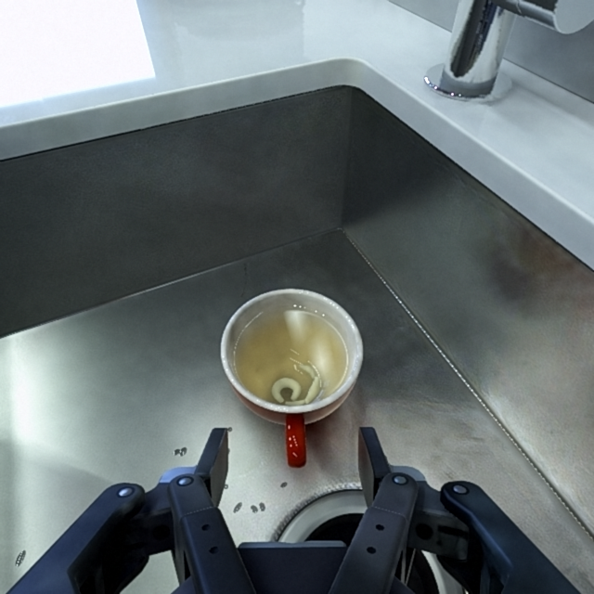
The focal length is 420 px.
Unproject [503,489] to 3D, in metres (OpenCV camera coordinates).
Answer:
(0.133, 0.124, 0.274)

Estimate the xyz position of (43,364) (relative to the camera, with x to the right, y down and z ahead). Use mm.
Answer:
(-203, 54, 339)

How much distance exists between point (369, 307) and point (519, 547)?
0.868 ft

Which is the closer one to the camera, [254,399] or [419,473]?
[419,473]

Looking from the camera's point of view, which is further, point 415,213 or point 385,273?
point 385,273

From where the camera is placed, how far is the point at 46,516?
270 mm

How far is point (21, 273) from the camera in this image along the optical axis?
32.2cm

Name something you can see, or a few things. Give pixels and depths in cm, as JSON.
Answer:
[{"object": "red mug", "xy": [303, 342], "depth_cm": 29.3}, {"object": "chrome faucet", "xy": [469, 79], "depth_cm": 26.1}]

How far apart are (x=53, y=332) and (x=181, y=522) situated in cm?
29.5

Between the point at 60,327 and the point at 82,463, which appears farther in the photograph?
the point at 60,327

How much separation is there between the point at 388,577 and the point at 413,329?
0.873 feet

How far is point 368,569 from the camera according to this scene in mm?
103

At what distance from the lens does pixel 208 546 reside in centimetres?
11.1

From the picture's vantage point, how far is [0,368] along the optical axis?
0.34m

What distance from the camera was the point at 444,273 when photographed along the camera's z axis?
300 millimetres

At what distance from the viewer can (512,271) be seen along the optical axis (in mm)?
240

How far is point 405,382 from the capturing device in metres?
0.33

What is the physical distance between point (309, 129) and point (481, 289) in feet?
0.60
